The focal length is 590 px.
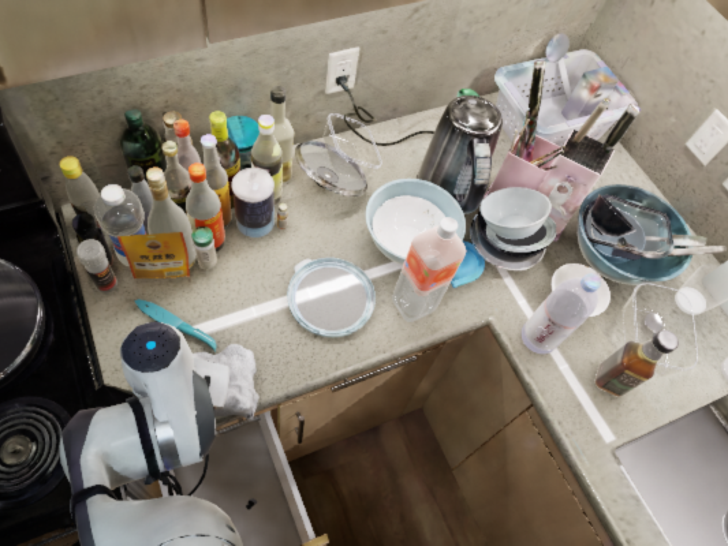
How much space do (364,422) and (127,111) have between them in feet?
3.592

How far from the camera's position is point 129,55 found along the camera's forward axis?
0.736m

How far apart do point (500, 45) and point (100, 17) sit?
1080 mm

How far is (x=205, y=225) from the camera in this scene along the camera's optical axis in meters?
1.189

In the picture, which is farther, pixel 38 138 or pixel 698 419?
pixel 698 419

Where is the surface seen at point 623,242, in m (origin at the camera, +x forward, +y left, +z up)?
(1.302, -0.563, 0.067)

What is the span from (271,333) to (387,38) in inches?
27.25

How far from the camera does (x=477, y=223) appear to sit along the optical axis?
1.333m

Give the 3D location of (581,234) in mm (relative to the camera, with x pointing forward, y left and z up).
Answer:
(1325, -481, 86)

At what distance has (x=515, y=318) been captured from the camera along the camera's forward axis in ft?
4.287

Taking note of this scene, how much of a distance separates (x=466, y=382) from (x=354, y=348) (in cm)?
47.6

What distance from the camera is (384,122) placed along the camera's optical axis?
1549mm

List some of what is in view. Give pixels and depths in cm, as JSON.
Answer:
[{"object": "clear bottle", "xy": [432, 273], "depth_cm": 108.1}, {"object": "cabinet door", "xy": [518, 466], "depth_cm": 143.7}, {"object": "brown bottle", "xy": [613, 380], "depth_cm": 119.4}, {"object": "round lid", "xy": [325, 307], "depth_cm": 125.6}]

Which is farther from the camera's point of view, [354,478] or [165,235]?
[354,478]

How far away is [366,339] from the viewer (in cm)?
123.5

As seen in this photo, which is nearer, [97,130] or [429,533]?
[97,130]

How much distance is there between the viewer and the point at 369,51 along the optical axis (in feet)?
4.315

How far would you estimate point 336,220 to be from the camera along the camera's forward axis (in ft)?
4.510
